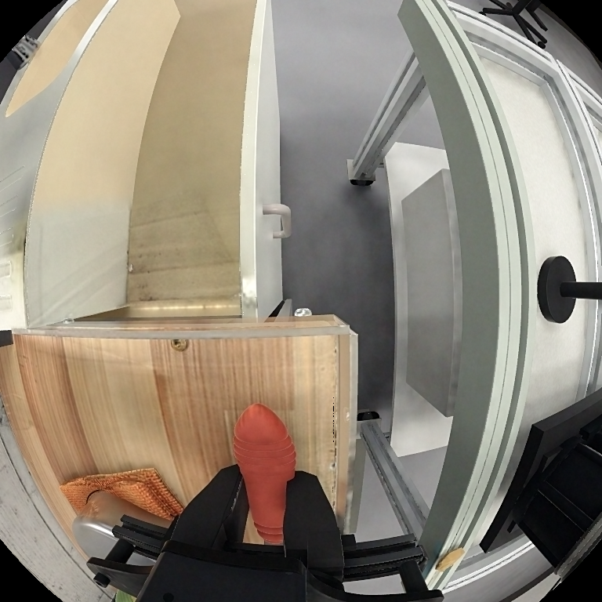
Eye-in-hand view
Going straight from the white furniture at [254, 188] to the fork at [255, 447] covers 15.8 centimeters.
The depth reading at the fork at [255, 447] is 7.6 centimeters.
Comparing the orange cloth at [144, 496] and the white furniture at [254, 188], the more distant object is the white furniture.
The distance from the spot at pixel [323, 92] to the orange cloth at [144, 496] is 85.5 centimeters.
